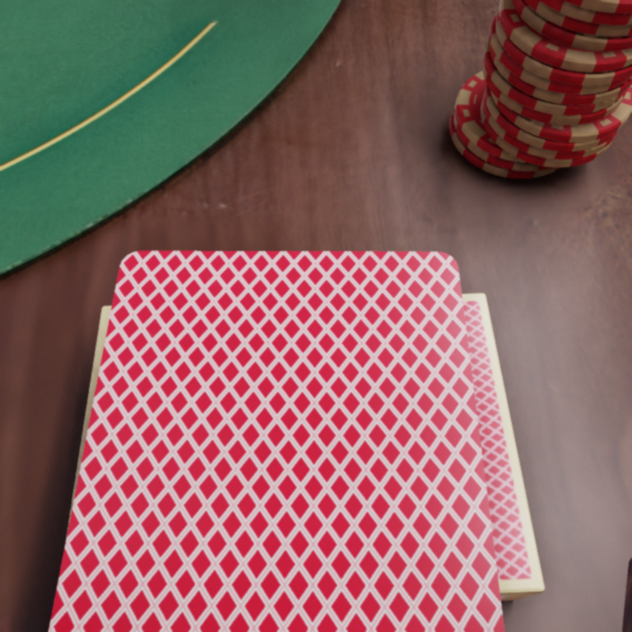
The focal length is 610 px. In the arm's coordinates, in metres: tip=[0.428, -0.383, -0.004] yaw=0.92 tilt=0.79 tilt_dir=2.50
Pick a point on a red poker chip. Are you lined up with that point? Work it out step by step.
Red poker chip: pixel (618, 118)
Going straight down, the gripper lands at: (288, 599)
Error right in the picture: about 0.086 m
Error up in the picture: about 0.120 m
Picture right, in the arm's axes = (cos(yaw), sin(yaw)) = (cos(0.92), sin(0.92)) = (0.606, 0.796)
Picture up, in the arm's axes = (-sin(yaw), cos(yaw)) = (-0.796, 0.606)
Move = error right * picture right + error up * picture up = 0.086 * (0.606, 0.796) + 0.120 * (-0.796, 0.606) = (-0.043, 0.141) m
New position = tip + move = (0.428, -0.383) + (-0.043, 0.141) = (0.385, -0.242) m
Length of the move = sqrt((-0.043)^2 + 0.141^2) = 0.147 m
Lined up (within 0.02 m)? 0.147 >= 0.02, so no
